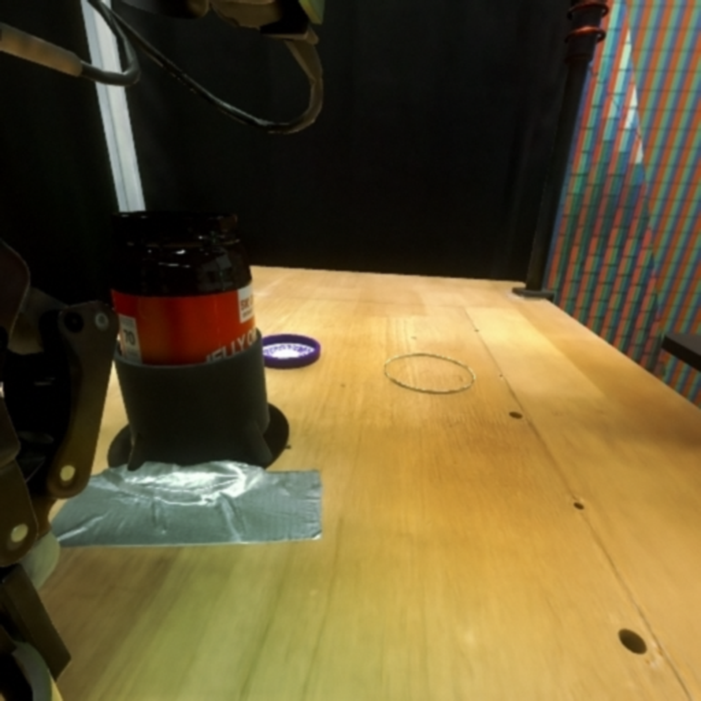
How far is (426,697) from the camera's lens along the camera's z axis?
0.411ft

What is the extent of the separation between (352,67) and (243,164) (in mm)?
273

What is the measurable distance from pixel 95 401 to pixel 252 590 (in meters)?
0.095

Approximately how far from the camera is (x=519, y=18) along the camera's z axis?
730 mm

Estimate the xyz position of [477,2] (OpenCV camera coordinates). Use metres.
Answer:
(0.229, -0.631, 0.715)

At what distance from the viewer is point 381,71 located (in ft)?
2.416

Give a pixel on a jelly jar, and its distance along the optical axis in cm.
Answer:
(195, 264), 18.3 cm

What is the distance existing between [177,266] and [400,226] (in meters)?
0.724

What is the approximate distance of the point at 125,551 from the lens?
171 mm

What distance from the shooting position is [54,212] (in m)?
0.702

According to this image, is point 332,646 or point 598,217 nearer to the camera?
point 332,646

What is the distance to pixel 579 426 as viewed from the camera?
0.280m

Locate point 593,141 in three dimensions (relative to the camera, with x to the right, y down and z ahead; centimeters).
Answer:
(53.4, -45.9, 86.8)

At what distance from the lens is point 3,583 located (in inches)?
3.81

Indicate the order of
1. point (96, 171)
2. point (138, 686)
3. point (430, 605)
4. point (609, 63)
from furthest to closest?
1. point (609, 63)
2. point (96, 171)
3. point (430, 605)
4. point (138, 686)

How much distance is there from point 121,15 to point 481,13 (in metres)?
0.691

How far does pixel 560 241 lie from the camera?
95.0 centimetres

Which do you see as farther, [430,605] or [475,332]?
[475,332]
